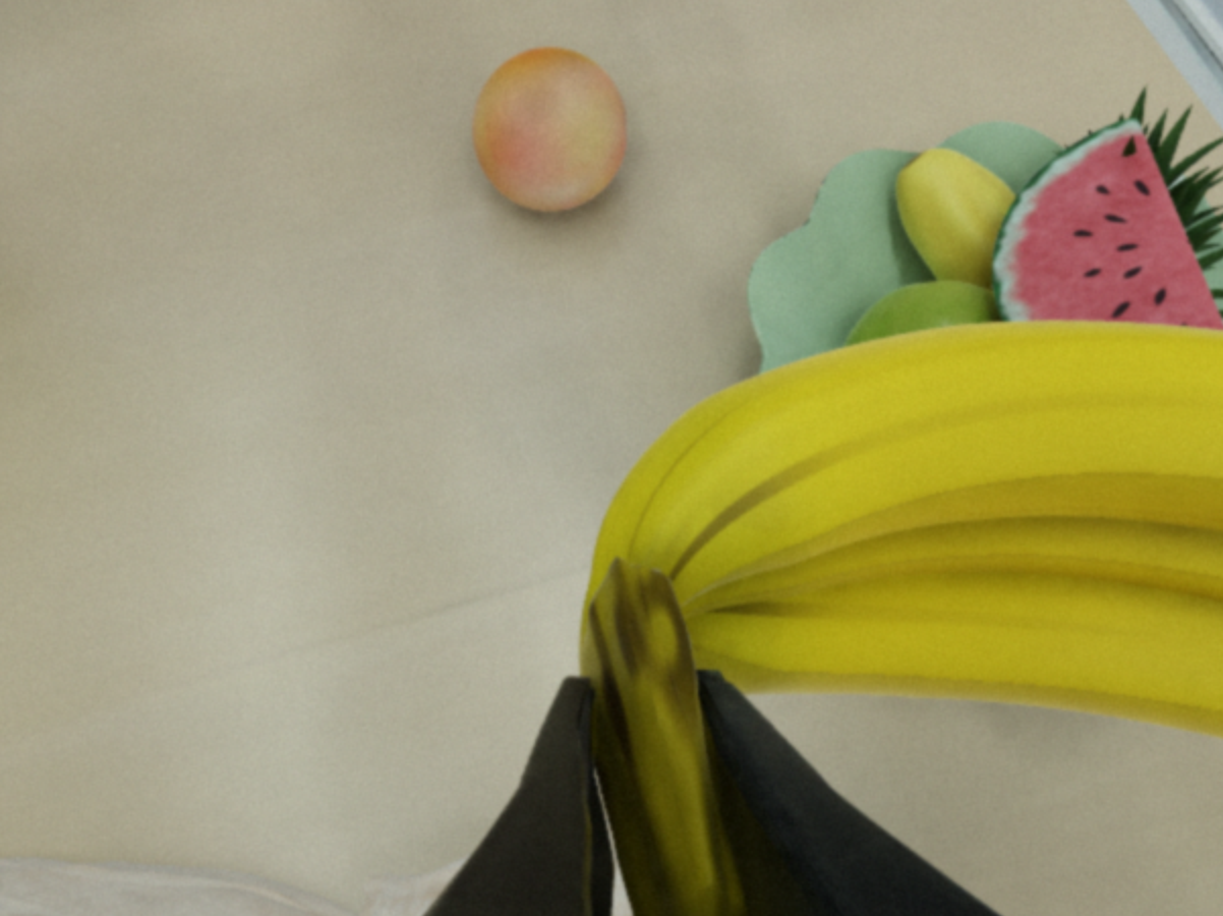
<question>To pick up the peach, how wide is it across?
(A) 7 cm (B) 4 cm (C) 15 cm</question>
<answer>A</answer>
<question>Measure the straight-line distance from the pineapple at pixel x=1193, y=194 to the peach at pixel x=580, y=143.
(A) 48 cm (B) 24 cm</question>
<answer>B</answer>
